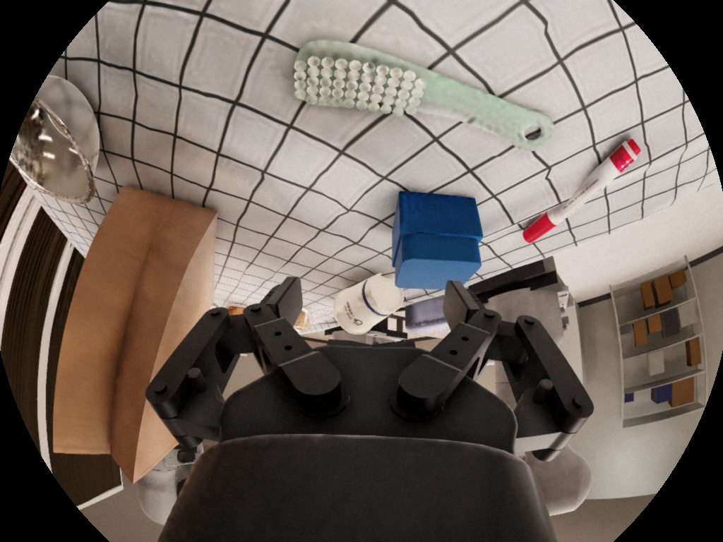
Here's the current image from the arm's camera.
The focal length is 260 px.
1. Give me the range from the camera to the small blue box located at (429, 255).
Roughly 0.167 meters.
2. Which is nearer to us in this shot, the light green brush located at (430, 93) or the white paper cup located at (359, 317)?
The light green brush.
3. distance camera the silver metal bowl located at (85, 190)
Roughly 0.111 meters.
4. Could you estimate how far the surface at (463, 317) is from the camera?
Roughly 0.111 meters.
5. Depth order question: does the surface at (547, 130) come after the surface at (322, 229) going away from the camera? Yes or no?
No.
